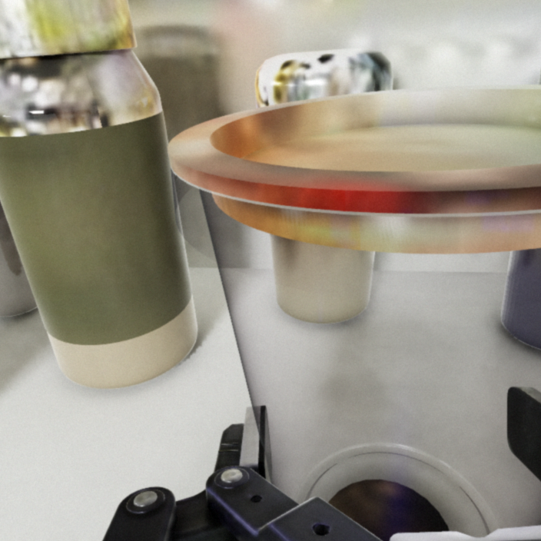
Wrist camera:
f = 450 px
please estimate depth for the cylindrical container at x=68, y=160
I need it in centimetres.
It's about 16.8 cm away.
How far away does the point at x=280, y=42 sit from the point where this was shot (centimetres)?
I'd say 25.6 cm.
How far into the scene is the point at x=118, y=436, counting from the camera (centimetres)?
About 19.7 cm from the camera.
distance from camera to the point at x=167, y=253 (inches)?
Estimated at 8.2 in.
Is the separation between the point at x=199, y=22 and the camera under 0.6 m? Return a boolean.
True
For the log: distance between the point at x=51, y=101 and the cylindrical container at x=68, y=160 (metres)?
About 0.021 m, straight-line.
